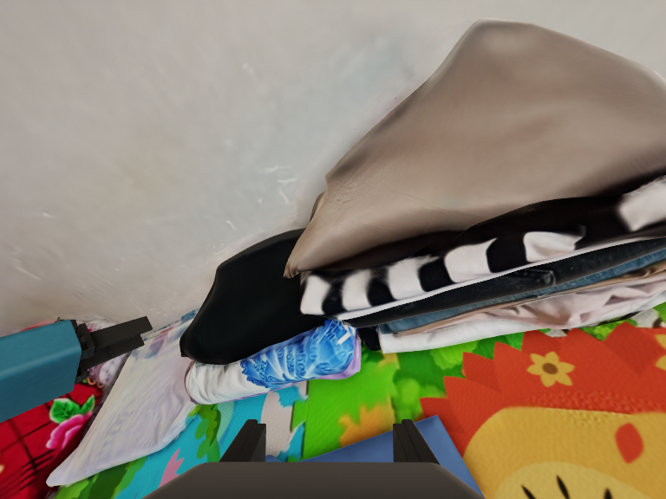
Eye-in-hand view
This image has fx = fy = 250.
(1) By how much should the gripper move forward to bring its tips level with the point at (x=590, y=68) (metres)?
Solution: Approximately 0.087 metres.
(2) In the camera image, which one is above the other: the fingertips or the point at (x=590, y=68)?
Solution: The point at (x=590, y=68).
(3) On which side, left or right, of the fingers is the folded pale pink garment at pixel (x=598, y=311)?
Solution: Right.
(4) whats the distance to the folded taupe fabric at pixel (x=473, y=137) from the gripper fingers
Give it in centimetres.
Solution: Approximately 25.4 centimetres.
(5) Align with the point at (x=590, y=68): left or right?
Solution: Right.
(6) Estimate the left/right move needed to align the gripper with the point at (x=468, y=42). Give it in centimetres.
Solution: Right: 15.6 centimetres.
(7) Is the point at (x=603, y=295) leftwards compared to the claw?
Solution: No.
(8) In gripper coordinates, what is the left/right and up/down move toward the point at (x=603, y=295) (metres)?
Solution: Right: 0.232 metres / up: 0.041 metres.
